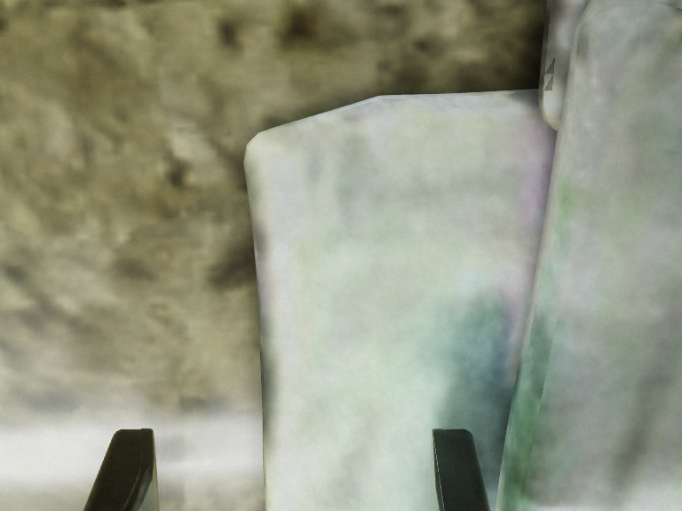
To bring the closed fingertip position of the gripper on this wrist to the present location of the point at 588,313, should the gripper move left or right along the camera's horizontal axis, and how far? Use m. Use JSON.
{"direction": "right", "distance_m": 0.042}

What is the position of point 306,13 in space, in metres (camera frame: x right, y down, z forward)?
(-0.005, -0.036, 0.154)

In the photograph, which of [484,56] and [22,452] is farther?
[22,452]

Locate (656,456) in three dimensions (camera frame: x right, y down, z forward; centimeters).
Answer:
(4.6, 3.0, 15.3)

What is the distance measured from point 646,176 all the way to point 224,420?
8.0cm

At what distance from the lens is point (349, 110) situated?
15.4cm

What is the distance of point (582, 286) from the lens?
145mm

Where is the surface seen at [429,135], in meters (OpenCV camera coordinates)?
(0.013, -0.018, 0.155)

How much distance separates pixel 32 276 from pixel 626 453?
0.317ft

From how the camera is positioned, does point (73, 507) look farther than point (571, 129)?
Yes

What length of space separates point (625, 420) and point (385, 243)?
0.044 m

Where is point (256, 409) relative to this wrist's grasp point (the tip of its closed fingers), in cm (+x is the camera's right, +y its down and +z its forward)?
(-0.7, -0.9, 0.7)

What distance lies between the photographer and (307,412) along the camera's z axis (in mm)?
170

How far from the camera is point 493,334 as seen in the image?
0.164 m

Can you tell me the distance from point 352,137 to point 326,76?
1.1cm

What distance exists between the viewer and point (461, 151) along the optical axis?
0.156 meters

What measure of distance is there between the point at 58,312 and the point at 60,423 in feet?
0.067

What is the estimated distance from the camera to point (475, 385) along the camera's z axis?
0.168 metres

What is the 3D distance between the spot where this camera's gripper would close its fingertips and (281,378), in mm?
15

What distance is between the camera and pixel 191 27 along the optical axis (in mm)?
155

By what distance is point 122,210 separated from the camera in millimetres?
164

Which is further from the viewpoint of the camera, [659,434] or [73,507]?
[73,507]

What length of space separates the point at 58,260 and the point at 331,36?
0.057m

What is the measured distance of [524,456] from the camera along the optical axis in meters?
0.156
